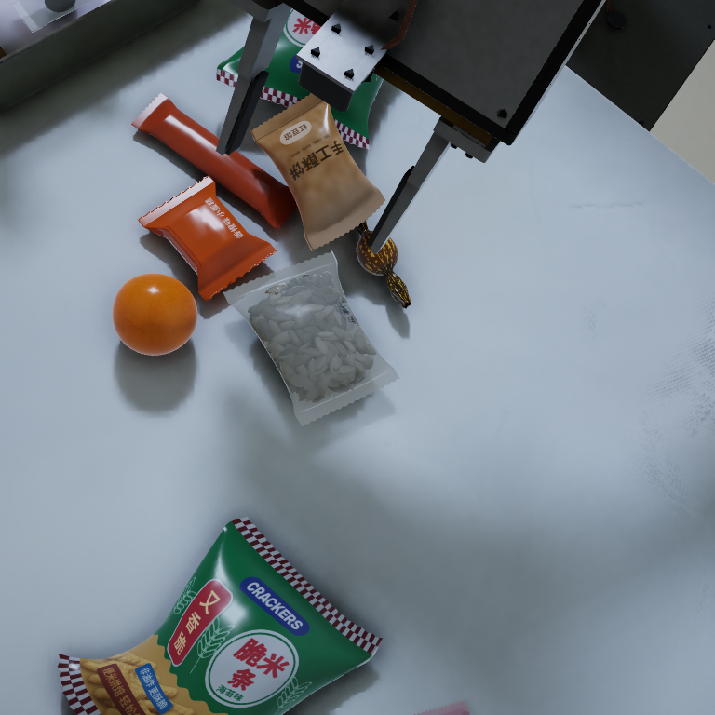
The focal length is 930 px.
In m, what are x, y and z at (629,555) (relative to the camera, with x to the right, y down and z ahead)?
(0.159, 0.115, 0.542)

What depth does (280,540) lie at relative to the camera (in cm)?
51.2

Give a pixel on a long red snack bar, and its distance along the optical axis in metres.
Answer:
(205,158), 0.568 metres

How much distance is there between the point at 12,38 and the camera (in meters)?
0.583

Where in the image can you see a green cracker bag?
(268, 657)

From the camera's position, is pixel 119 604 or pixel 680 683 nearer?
pixel 119 604

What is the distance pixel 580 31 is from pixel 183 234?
267mm

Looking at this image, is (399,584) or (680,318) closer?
(399,584)

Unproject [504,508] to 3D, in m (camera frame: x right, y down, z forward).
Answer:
(0.085, 0.088, 0.539)

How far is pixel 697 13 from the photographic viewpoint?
4.308 feet

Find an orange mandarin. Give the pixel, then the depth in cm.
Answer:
[149,325], 49.8 cm

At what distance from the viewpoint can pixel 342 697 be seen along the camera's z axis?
1.611 feet

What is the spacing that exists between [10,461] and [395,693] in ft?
0.790

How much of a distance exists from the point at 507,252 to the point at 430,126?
0.330ft

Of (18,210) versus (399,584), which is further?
(18,210)

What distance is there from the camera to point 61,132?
57.0cm

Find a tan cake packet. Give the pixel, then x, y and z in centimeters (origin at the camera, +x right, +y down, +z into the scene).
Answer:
(338, 186), at (-1.1, -9.9, 53.9)

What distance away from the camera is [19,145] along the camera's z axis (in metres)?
0.563

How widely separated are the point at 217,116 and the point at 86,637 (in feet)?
1.054

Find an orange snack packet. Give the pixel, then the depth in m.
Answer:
[190, 225], 0.541 m

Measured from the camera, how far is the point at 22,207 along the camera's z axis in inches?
21.66

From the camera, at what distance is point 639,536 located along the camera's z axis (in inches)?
21.54
